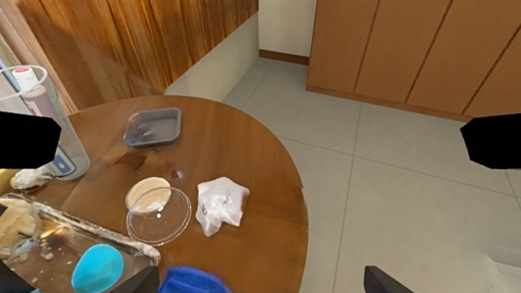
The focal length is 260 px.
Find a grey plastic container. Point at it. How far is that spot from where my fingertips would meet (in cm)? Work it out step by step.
Where the fingertips would meet: at (261, 277), depth ≈ 10.8 cm
Grey plastic container: at (139, 129), depth ≈ 54.0 cm
Ahead = object depth - fingertip depth = 54.0 - 10.8 = 43.2 cm
Right of the fingertips ≈ -26.2 cm
Down from the fingertips ≈ -6.3 cm
Total distance = √(ahead² + right² + down²) = √(43.2² + (-26.2)² + (-6.3)²) = 50.9 cm
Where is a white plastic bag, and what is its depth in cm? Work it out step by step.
Position in the image: (223, 193)
Edges: (196, 212), (247, 195)
Size in the image = √((247 - 196)² + (212 - 195)²) = 54 px
Physical size ≈ 8.3 cm
Distance = focal length × physical size / size in the image = 260 × 8.3 / 54 = 40.0 cm
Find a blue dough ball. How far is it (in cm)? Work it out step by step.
Position in the image: (92, 263)
Edges: (82, 256), (111, 285)
Size in the image = √((111 - 82)² + (285 - 256)²) = 41 px
Physical size ≈ 4.9 cm
Distance = focal length × physical size / size in the image = 260 × 4.9 / 41 = 31.1 cm
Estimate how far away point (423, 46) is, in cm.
150.6
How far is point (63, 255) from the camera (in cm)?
34.6
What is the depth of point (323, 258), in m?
1.077
